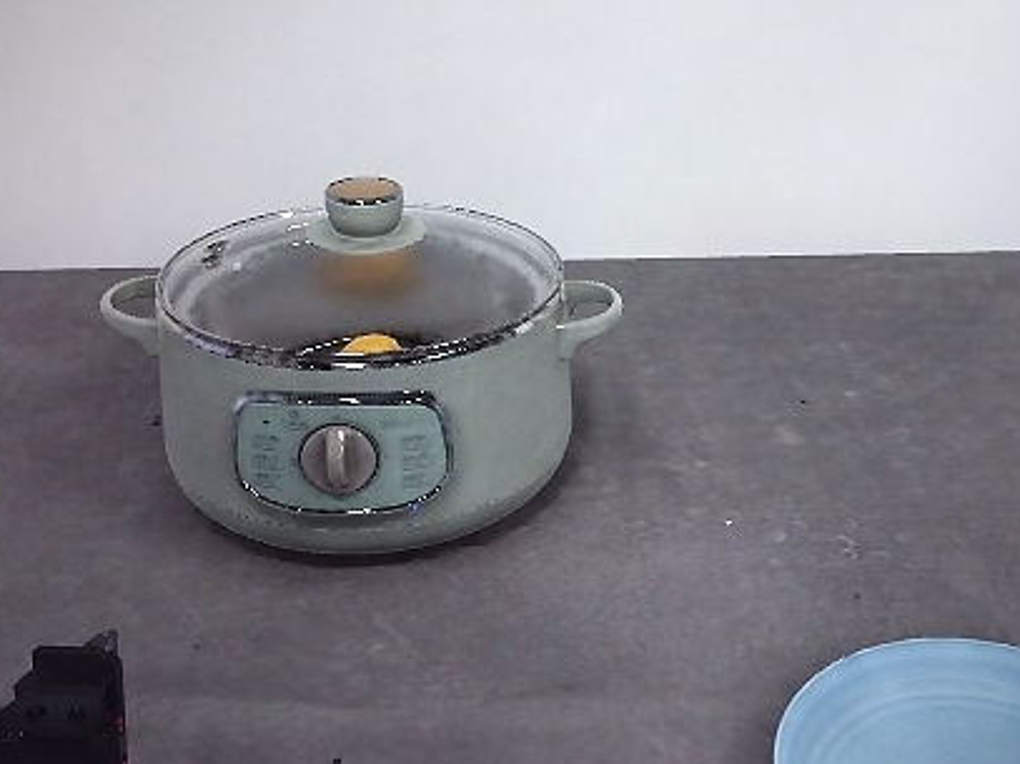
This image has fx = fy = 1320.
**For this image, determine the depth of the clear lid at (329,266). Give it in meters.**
It's roughly 0.743 metres from the lens.

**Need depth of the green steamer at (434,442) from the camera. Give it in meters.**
0.715 metres or so.

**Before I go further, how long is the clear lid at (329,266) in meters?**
Roughly 0.237 metres.

